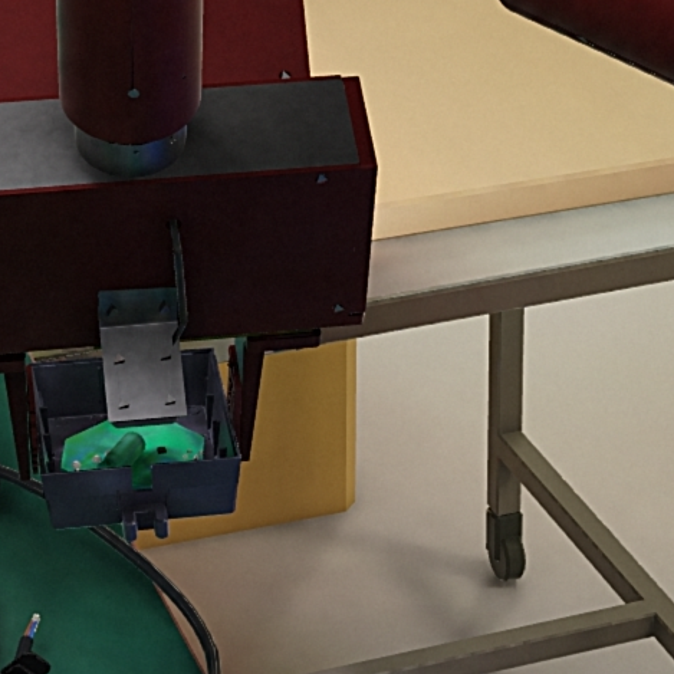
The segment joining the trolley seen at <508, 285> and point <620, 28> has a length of 44 inches.
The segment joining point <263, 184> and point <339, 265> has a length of 2 inches.
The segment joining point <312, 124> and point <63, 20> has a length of 4 inches.
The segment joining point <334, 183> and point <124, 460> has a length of 7 inches.
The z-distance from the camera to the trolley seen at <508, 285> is 77 inches.
